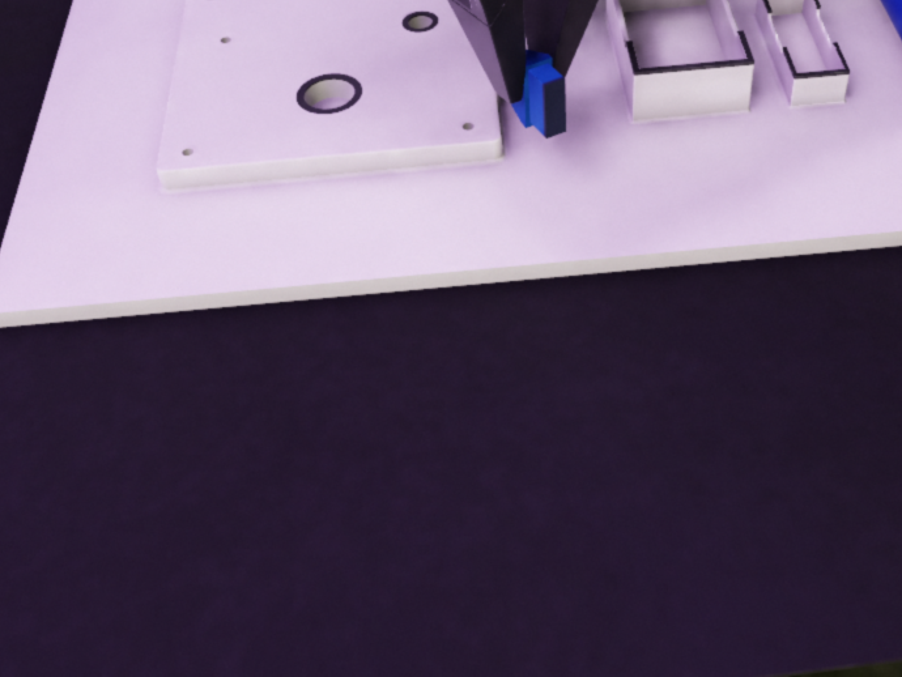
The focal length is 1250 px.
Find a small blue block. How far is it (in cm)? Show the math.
Location: (535, 109)
Endpoints: (538, 52), (538, 130)
Size in the image = 130 - 52 = 78 px
Real size ≈ 2.2 cm
Distance = focal length × real size / size in the image = 1250 × 2.2 / 78 = 35.3 cm
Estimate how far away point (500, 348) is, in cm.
35.7
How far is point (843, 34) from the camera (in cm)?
43.9
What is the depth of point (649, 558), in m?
0.31
